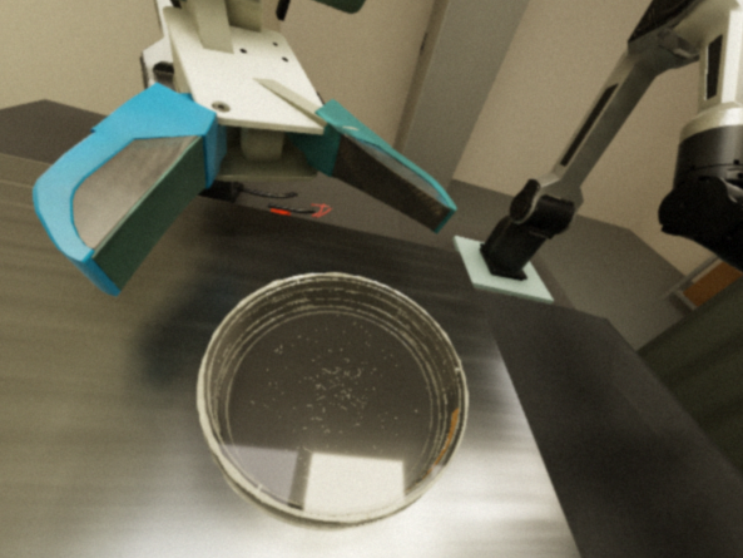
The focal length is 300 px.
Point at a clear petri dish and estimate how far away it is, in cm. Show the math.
Position in the image: (301, 408)
Edge pixels: (236, 307), (423, 494)
Span in the image = √((423 - 236)² + (494 - 307)²) = 264 px
True span ≈ 9.4 cm
Distance from the camera = focal length · true span / span in the image = 300 · 9.4 / 264 = 10.7 cm
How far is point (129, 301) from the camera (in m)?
0.133
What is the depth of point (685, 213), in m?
0.288
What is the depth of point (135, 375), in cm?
11.2
